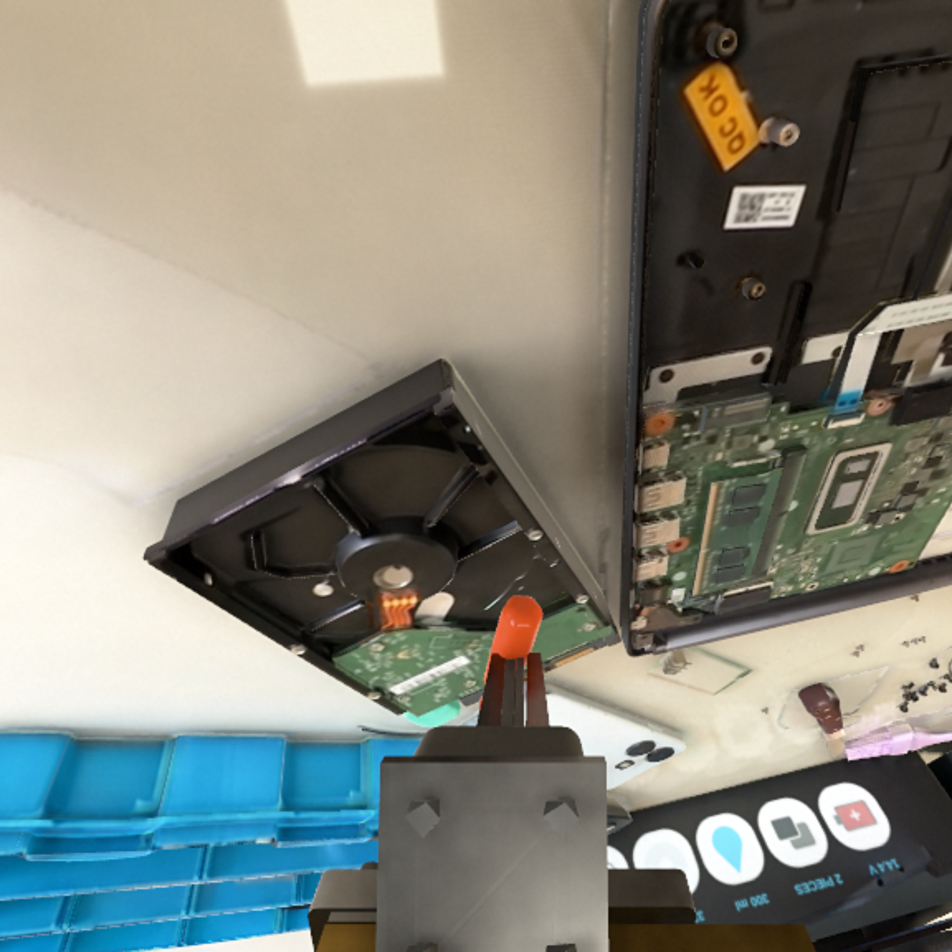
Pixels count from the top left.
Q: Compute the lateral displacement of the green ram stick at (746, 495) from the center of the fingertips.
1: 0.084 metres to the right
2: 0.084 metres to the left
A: 1
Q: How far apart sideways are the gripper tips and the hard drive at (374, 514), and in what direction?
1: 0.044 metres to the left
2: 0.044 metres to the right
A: 1
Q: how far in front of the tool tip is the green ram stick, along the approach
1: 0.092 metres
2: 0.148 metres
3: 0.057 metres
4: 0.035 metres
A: 3
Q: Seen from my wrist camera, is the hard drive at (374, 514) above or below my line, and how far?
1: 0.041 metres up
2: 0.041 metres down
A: 1
